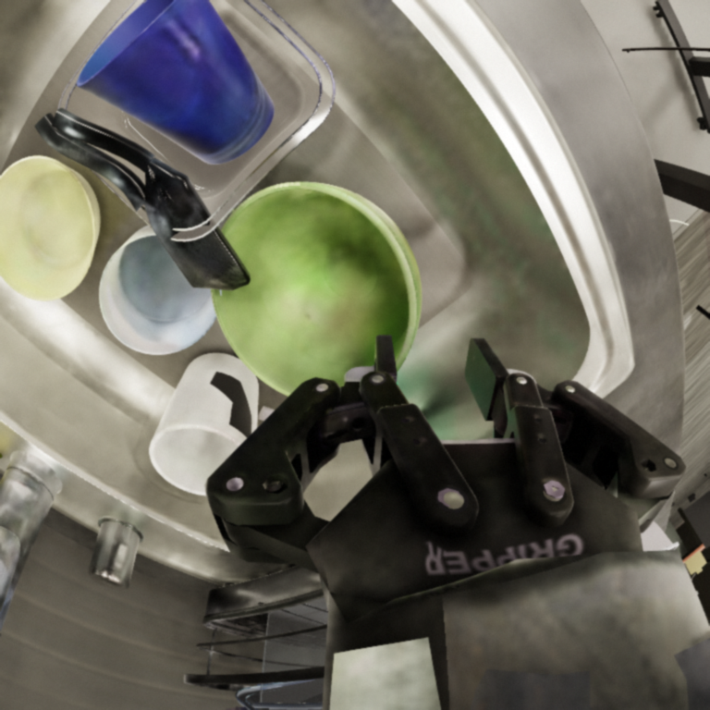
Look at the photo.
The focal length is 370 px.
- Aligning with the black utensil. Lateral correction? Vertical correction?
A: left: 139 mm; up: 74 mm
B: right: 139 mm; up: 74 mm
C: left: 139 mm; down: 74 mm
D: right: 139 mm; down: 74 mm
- A
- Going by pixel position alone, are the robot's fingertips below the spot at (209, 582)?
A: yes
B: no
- B
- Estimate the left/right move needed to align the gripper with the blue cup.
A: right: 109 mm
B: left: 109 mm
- B
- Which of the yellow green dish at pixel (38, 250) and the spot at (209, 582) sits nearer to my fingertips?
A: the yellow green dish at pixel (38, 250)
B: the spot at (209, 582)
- A
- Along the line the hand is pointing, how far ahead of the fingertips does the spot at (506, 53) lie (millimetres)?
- 6 mm
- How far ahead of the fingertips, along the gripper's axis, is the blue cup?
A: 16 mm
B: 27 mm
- B
